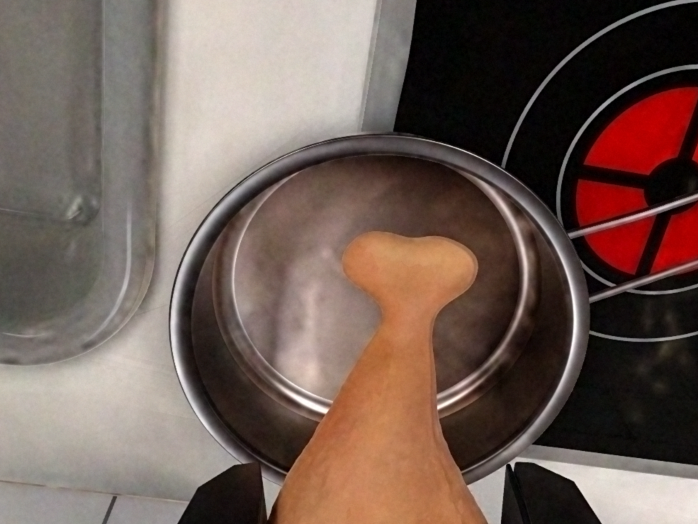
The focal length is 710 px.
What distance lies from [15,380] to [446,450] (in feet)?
0.476

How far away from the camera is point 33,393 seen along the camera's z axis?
0.700 ft

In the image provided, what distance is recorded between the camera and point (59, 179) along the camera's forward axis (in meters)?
0.252

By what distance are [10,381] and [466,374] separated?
0.443ft

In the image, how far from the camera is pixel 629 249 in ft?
0.617

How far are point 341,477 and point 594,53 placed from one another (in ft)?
0.379

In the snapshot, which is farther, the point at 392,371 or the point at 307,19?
the point at 307,19

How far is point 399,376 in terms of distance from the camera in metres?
0.120

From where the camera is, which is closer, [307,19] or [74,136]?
[307,19]

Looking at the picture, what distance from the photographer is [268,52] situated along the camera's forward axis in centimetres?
17.1

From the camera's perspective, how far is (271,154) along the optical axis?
0.182 m

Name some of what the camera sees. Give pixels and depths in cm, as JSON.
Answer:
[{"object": "toy chicken drumstick", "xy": [387, 464], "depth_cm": 11.6}]

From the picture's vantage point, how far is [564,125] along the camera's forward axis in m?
0.174

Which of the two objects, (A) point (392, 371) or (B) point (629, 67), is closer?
(A) point (392, 371)

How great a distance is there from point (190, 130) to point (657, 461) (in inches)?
6.71

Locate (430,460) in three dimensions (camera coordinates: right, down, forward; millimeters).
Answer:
(14, 34, 120)

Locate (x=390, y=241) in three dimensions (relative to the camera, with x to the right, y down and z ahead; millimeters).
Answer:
(7, -4, 124)

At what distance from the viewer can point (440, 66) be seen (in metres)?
0.168
